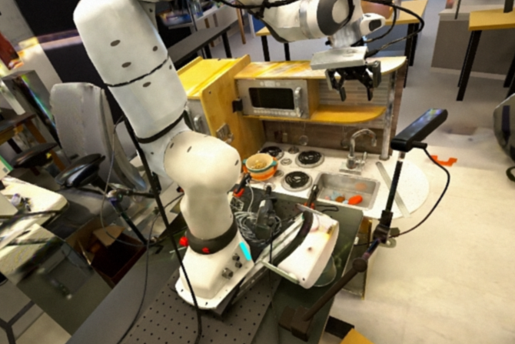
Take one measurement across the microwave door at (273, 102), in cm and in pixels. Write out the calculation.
Physical size ≈ 16.5 cm
Edge pixels: (273, 78), (273, 116)
Size in the image = 116 − 78 = 38 px
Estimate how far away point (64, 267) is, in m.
1.013
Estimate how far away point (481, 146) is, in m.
2.040
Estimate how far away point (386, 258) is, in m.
1.545
